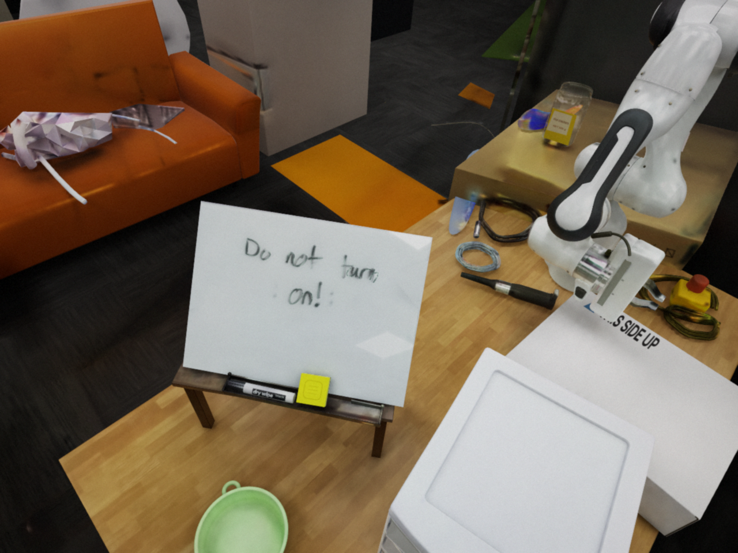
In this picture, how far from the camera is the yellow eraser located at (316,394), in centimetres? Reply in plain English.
Looks like 76.5 cm.

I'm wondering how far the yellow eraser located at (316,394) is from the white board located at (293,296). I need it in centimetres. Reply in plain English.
I get 17.2 cm.

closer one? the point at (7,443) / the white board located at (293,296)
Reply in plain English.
It's the white board located at (293,296).

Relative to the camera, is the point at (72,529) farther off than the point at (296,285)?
Yes.

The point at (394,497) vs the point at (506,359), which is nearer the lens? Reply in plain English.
Going with the point at (506,359).

